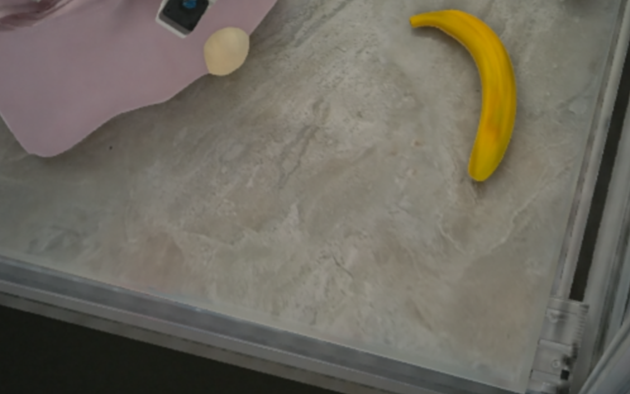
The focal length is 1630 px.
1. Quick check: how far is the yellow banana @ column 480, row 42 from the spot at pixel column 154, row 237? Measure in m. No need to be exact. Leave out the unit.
0.4
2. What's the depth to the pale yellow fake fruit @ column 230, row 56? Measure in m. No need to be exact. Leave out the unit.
1.6
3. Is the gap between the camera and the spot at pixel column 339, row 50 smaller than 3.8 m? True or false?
True
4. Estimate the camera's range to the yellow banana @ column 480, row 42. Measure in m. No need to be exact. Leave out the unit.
1.6
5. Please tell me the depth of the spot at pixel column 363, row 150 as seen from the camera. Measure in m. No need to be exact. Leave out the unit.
1.6
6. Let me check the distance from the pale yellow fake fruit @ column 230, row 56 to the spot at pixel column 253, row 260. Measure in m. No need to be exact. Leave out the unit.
0.2
